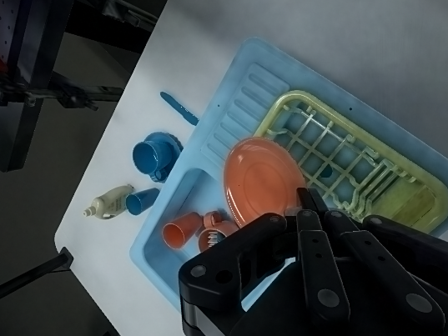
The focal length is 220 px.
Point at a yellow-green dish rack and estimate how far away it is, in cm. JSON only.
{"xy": [410, 191], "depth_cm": 20.5}
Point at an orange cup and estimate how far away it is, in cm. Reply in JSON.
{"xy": [184, 230], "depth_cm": 32.5}
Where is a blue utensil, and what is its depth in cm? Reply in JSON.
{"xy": [193, 119], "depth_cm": 39.0}
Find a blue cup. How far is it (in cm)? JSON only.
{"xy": [133, 204], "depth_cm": 42.3}
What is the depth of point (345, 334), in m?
0.06
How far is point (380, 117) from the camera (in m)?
0.20
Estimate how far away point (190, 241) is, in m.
0.39
